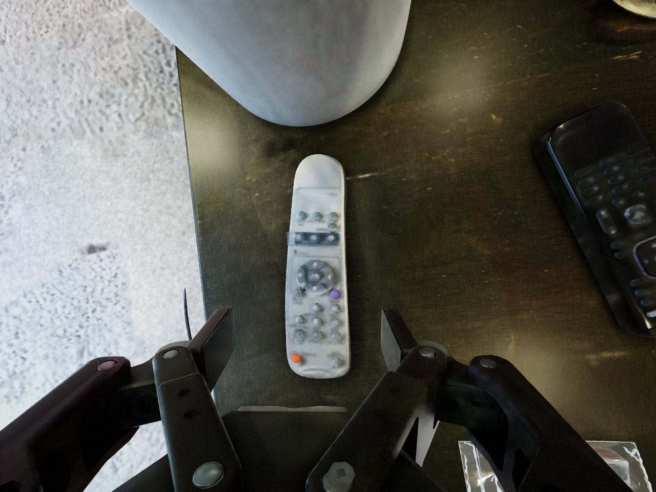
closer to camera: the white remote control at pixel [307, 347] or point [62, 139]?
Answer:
white remote control at pixel [307, 347]
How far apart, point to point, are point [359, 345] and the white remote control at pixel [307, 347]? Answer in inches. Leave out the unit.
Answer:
1.6
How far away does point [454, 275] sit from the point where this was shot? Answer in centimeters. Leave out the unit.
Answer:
24.2
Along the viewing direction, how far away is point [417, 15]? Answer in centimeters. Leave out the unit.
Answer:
25.7
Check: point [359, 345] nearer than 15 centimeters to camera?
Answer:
no
